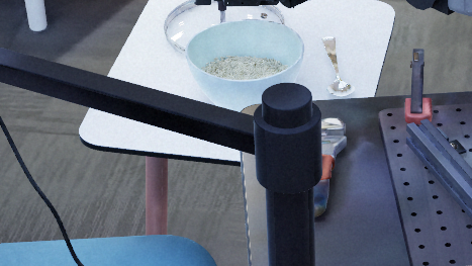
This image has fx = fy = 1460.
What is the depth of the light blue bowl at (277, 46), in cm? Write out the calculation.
True size ~ 15.2 cm
Edge pixels: (195, 80), (301, 37)
Size in pixels = sqrt((301 - 195)**2 + (80 - 37)**2) = 114 px
Distance from the camera = focal length * true size / size in pixels = 1460 * 15.2 / 114 = 194.7 cm
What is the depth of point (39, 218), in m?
2.69
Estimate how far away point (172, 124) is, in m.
1.03
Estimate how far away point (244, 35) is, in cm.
191.1
